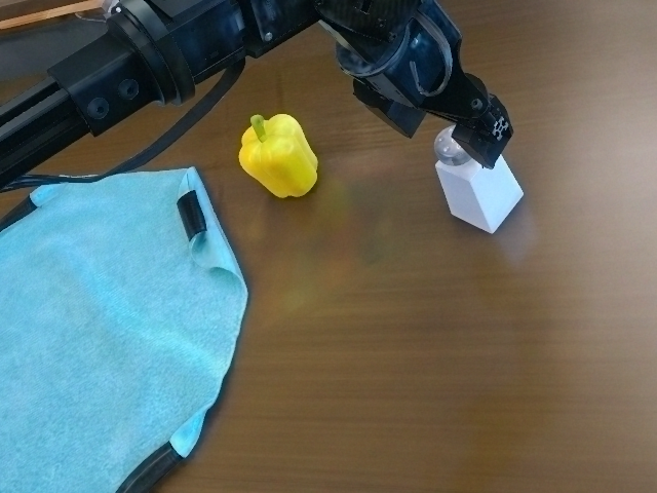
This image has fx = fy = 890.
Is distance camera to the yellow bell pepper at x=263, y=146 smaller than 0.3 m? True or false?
false

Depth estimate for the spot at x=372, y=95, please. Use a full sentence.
The camera sees the spot at x=372, y=95 at a depth of 0.494 m.

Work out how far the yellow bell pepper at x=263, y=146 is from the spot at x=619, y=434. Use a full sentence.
The segment joining the yellow bell pepper at x=263, y=146 and the spot at x=619, y=434 has a length of 0.302 m.

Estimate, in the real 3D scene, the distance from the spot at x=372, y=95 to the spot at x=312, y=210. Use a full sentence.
The distance of the spot at x=372, y=95 from the spot at x=312, y=210 is about 0.166 m.

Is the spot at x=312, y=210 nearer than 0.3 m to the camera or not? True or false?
false

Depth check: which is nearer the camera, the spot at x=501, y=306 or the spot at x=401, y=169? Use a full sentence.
Comparing how far the spot at x=501, y=306 and the spot at x=401, y=169 are from the camera, the nearer is the spot at x=501, y=306.

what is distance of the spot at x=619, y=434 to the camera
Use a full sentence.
The camera depth at the spot at x=619, y=434 is 0.475 m.

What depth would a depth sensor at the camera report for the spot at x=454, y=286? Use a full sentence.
From the lens, the spot at x=454, y=286 is about 0.564 m away.

